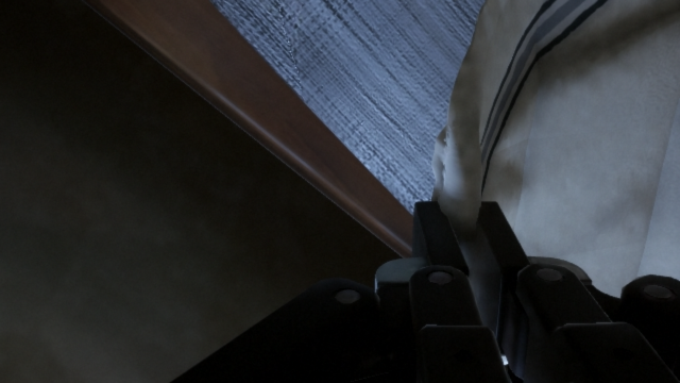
Q: Estimate, in the real 3D scene, the distance from the spot at 272,349 to the spot at 106,272. I need it in millimeters.
A: 201 millimeters
Q: In terms of distance to the camera, which is greater: the spot at 272,349 or the spot at 224,166?
A: the spot at 224,166
Q: The spot at 106,272 — depth? I need it in millimeters.
A: 283 millimeters
Q: does the camera sit more than 850 millimeters from the spot at 96,37
Yes or no?
A: no
Q: Tell me the distance between the camera and the spot at 623,206. I need it in millimeters.
A: 259 millimeters
Q: Which sits closer to the camera, the spot at 244,161 or the spot at 303,1, in this frame?
A: the spot at 303,1
